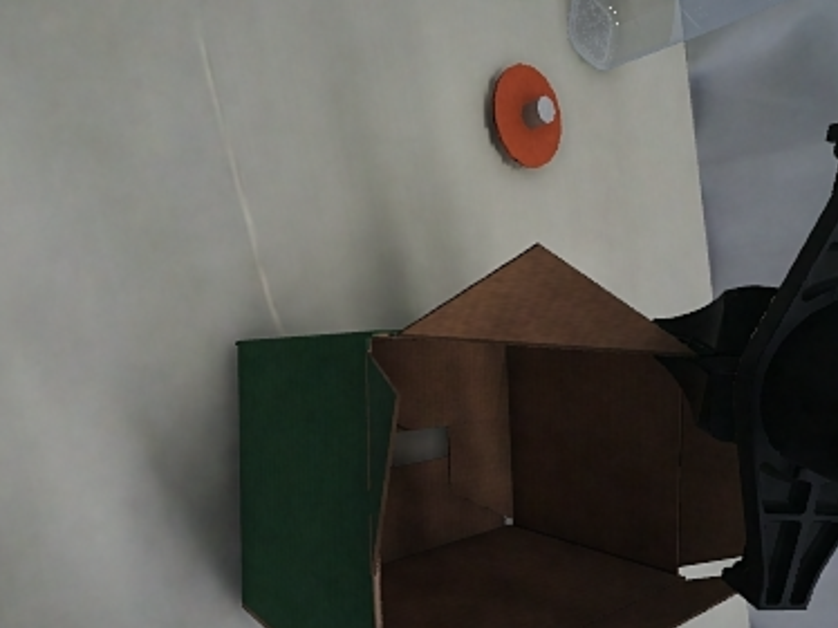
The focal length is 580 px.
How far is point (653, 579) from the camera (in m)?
0.324
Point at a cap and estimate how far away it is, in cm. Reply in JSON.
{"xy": [529, 97], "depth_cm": 42.5}
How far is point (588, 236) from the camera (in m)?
0.485
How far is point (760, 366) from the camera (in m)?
0.183
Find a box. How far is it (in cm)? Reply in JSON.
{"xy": [650, 487], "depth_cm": 33.9}
